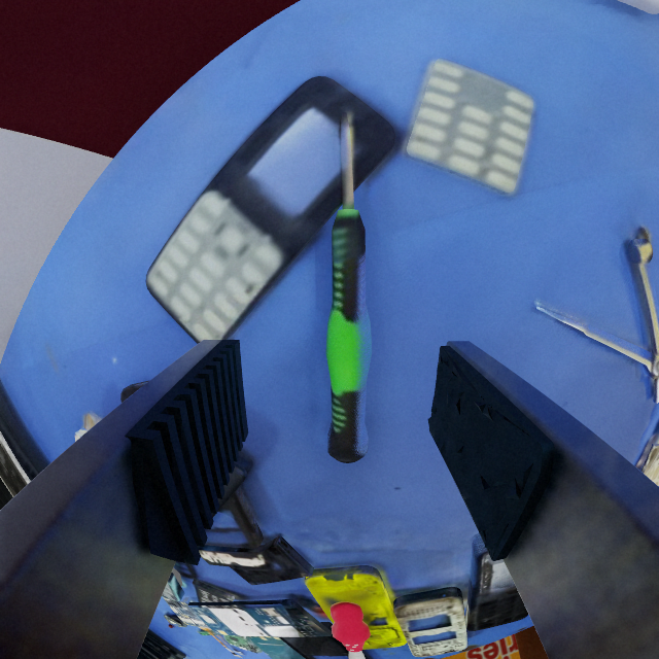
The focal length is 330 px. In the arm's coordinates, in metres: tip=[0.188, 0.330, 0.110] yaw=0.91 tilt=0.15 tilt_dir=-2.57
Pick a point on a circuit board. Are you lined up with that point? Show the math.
Circuit board: at (292, 615)
Where the gripper would land: (349, 351)
Gap right in the image ≈ -0.031 m
Gap up in the image ≈ -0.186 m
Image right, in the arm's axes = (cos(yaw), sin(yaw)) = (cos(0.91), sin(0.91)) = (0.614, 0.790)
Image up, in the arm's axes = (-sin(yaw), cos(yaw)) = (-0.790, 0.614)
Move = gap right × image right + gap up × image up = -0.031 × (0.614, 0.790) + (-0.186) × (-0.790, 0.614) = (0.128, -0.139) m
Target = tip + move = (0.188, 0.330) + (0.128, -0.139) = (0.316, 0.191) m
Length of the move = √(0.128² + (-0.139)²) = 0.189 m
Lined up (within 0.02 m)? 0.189 ≥ 0.02, so no
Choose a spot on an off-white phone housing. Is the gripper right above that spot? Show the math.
Off-white phone housing: at (437, 628)
Where the gripper would land: (349, 351)
Gap right in the image ≈ 0.067 m
Gap up in the image ≈ -0.200 m
Image right, in the arm's axes = (cos(yaw), sin(yaw)) = (cos(0.91), sin(0.91)) = (0.614, 0.790)
Image up, in the arm's axes = (-sin(yaw), cos(yaw)) = (-0.790, 0.614)
Move = gap right × image right + gap up × image up = 0.067 × (0.614, 0.790) + (-0.200) × (-0.790, 0.614) = (0.199, -0.070) m
Target = tip + move = (0.188, 0.330) + (0.199, -0.070) = (0.387, 0.260) m
Length of the move = √(0.199² + (-0.070)²) = 0.211 m
Lined up (within 0.02 m)? 0.211 ≥ 0.02, so no
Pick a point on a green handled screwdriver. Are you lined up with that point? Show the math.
Green handled screwdriver: at (349, 434)
Where the gripper would land: (349, 351)
Gap right in the image ≈ 0.001 m
Gap up in the image ≈ -0.032 m
Image right, in the arm's axes = (cos(yaw), sin(yaw)) = (cos(0.91), sin(0.91)) = (0.614, 0.790)
Image up, in the arm's axes = (-sin(yaw), cos(yaw)) = (-0.790, 0.614)
Move = gap right × image right + gap up × image up = 0.001 × (0.614, 0.790) + (-0.032) × (-0.790, 0.614) = (0.026, -0.019) m
Target = tip + move = (0.188, 0.330) + (0.026, -0.019) = (0.214, 0.311) m
Length of the move = √(0.026² + (-0.019)²) = 0.032 m
Lined up (within 0.02 m)? 0.032 ≥ 0.02, so no
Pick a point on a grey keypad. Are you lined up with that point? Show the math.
Grey keypad: at (452, 114)
Where the gripper would land: (349, 351)
Gap right in the image ≈ 0.037 m
Gap up in the image ≈ 0.087 m
Image right, in the arm's axes = (cos(yaw), sin(yaw)) = (cos(0.91), sin(0.91)) = (0.614, 0.790)
Image up, in the arm's axes = (-sin(yaw), cos(yaw)) = (-0.790, 0.614)
Move = gap right × image right + gap up × image up = 0.037 × (0.614, 0.790) + 0.087 × (-0.790, 0.614) = (-0.046, 0.083) m
Target = tip + move = (0.188, 0.330) + (-0.046, 0.083) = (0.142, 0.413) m
Length of the move = √((-0.046)² + 0.083²) = 0.095 m
Lined up (within 0.02 m)? 0.095 ≥ 0.02, so no
